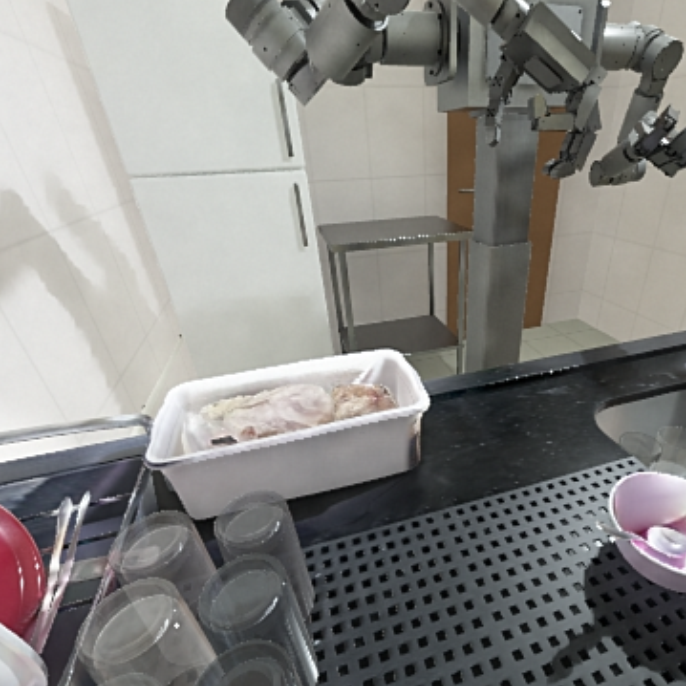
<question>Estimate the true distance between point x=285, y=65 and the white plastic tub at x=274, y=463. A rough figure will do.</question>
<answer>59 centimeters</answer>
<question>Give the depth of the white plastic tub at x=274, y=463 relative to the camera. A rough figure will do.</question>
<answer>49 centimeters</answer>
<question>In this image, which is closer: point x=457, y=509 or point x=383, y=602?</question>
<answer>point x=383, y=602</answer>
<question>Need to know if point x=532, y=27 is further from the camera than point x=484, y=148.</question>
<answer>no</answer>
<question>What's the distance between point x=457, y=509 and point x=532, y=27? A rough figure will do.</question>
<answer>59 centimeters</answer>
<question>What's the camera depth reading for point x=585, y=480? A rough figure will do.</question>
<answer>46 centimeters</answer>
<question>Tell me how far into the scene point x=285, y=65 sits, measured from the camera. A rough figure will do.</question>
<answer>69 centimeters</answer>
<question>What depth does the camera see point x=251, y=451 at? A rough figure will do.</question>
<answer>48 centimeters</answer>
